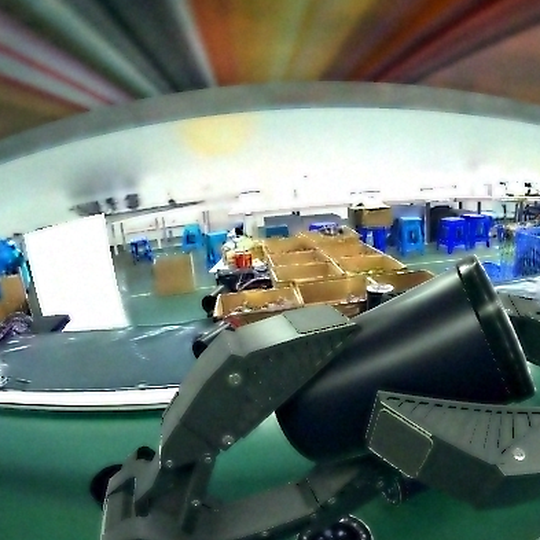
Which object lies further away from the lens, the surface at (250, 536) or the white rail at (120, 404)?
the white rail at (120, 404)
If I'm looking through this camera, how far away is the surface at (373, 46) (centimetres)?
about 31.9 cm
How far does the surface at (408, 51) lie from the point of view of this shot (centimetres)?
about 32.6 cm
what depth is the surface at (326, 274) at
Measure in centimetres.
about 116.2 cm
What's the distance to the surface at (334, 459) from the camera position (centimetres)?
about 13.3 cm
How much distance separates the camera from the surface at (160, 397) (centimetres)?
about 59.5 cm
the depth at the surface at (504, 65) (centimetres)?
about 31.7 cm
